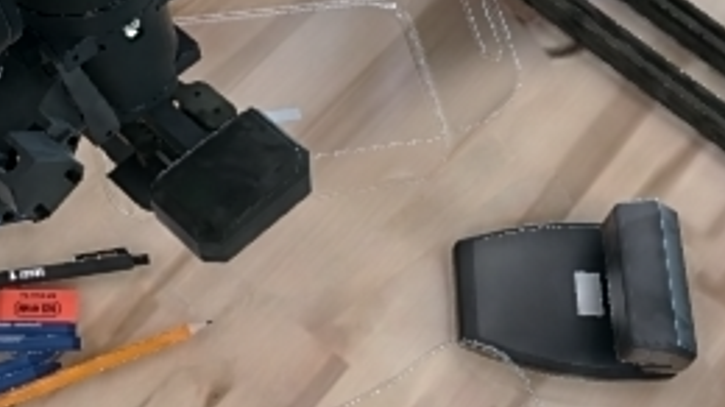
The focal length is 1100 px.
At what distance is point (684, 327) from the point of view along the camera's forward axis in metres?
0.644

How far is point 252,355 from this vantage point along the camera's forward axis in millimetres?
643

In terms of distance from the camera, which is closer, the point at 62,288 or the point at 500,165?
the point at 62,288

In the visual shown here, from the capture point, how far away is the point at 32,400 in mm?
608

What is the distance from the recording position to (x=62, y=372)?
611 mm

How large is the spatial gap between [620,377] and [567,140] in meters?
0.173

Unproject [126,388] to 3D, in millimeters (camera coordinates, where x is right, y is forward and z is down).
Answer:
(-135, 620, 106)

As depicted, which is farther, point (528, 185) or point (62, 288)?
point (528, 185)

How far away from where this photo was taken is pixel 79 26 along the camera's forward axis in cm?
38.9

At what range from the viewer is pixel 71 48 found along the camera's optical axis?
0.391 m

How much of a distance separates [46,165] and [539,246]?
37.6cm

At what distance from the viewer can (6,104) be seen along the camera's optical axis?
0.405 m

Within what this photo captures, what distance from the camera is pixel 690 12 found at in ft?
2.620

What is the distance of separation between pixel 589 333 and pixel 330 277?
16.2cm

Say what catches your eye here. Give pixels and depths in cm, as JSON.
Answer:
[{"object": "black pen", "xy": [12, 280], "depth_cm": 62.6}]

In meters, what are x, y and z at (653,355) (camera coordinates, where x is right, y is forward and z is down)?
(0.169, 0.638, 0.089)

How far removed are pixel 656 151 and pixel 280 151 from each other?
1.347 feet
